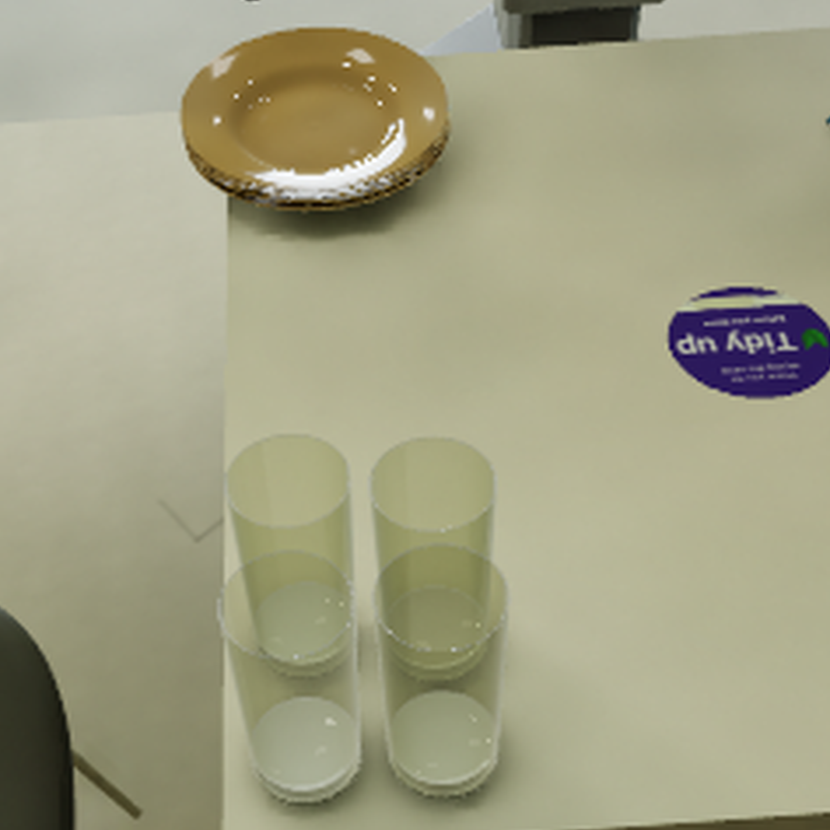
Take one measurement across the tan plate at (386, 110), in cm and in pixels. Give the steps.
Real size: about 22.5 cm
Edge pixels: (178, 110), (448, 110)
Size in pixels = 448 - 178 = 270 px
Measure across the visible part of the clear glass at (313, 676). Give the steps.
Real size: about 6.4 cm
Edge pixels: (235, 679), (356, 675)
Size in pixels = sqrt((356 - 235)^2 + (679 - 675)^2) = 121 px
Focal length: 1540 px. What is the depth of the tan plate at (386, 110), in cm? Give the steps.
Depth = focal length * real size / size in pixels = 1540 * 22.5 / 270 = 128.3 cm
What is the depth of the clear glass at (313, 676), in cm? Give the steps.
Depth = focal length * real size / size in pixels = 1540 * 6.4 / 121 = 81.5 cm
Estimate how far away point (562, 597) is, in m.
0.972
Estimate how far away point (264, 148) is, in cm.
128.6
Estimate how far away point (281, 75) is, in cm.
133.8
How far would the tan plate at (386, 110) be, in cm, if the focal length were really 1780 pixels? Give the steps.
Depth = focal length * real size / size in pixels = 1780 * 22.5 / 270 = 148.3 cm
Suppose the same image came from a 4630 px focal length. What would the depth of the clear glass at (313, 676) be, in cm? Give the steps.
Depth = focal length * real size / size in pixels = 4630 * 6.4 / 121 = 244.9 cm
